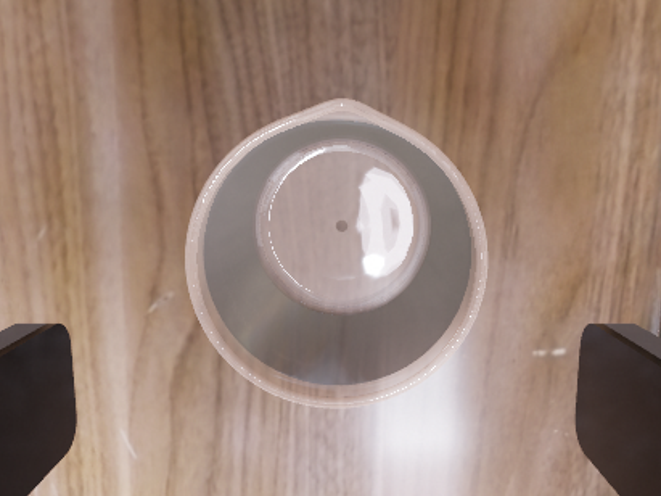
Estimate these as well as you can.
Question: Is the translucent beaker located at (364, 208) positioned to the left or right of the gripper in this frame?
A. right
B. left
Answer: A

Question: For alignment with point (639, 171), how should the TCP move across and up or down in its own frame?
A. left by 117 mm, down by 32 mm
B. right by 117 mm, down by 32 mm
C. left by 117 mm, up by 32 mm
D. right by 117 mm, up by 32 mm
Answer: D

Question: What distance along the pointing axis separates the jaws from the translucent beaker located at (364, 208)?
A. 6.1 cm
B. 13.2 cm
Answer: B

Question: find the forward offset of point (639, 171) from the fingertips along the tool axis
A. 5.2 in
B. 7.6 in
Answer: A

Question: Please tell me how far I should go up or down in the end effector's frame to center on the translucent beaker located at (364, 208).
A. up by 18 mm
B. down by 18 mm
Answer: A

